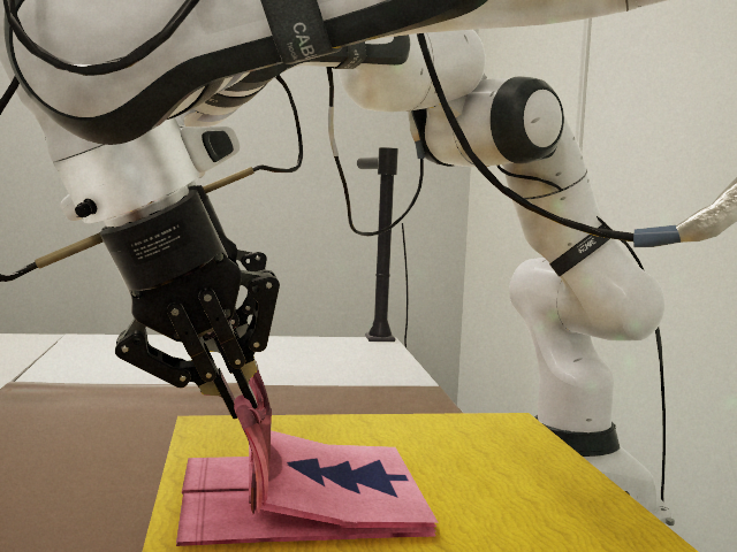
From the lens, the surface at (137, 253) is about 20.4 inches away.
The distance from the camera to the surface at (73, 77) comes out to 14.5 inches.
The surface at (61, 76) sits 14.5 inches from the camera.
The distance separating the surface at (200, 35) and the surface at (137, 253) is roughly 7.9 inches.
